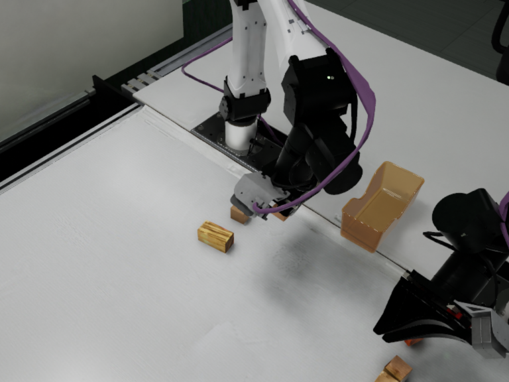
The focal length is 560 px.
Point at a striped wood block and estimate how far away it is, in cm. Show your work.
Pixel: (215, 235)
Endpoints: (198, 227), (232, 244)
Size in the image = sqrt((232 - 198)**2 + (244 - 227)**2) = 38 px
True size ~ 6.7 cm
Distance = focal length * true size / size in the image = 560 * 6.7 / 38 = 98.7 cm
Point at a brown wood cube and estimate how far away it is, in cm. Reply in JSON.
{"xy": [394, 371], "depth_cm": 79.8}
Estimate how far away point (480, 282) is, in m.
0.718
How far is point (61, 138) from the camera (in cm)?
142.9
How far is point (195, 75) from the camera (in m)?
1.327
